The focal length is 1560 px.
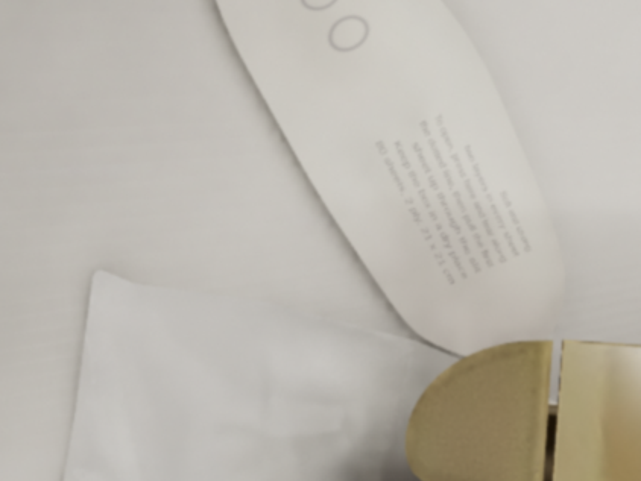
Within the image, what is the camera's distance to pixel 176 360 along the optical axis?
0.448m

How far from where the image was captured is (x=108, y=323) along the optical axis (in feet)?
1.471

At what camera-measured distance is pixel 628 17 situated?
0.453 metres

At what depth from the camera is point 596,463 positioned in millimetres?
333

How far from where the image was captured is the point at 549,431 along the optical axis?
44.1 cm

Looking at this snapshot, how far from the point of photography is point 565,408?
0.332 m

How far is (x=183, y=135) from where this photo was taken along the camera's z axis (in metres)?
0.455

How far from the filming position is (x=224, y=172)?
45.4 centimetres

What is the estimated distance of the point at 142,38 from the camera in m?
0.458

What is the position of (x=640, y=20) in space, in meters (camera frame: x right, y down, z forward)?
(0.091, -0.063, 0.453)

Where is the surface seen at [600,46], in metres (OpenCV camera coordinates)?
(0.080, -0.055, 0.453)
